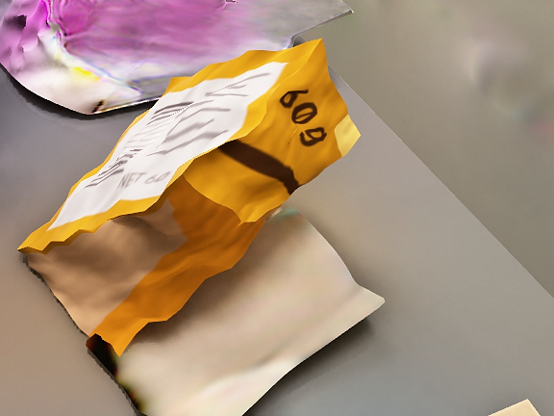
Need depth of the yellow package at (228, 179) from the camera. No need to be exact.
approximately 19 cm
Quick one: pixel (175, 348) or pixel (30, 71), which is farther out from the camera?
pixel (30, 71)
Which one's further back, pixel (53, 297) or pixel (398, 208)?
pixel (398, 208)
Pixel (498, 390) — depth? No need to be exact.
approximately 20 cm
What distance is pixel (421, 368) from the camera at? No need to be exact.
approximately 20 cm
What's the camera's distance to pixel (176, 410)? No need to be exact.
approximately 18 cm
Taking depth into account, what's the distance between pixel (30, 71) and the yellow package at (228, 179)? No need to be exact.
approximately 18 cm
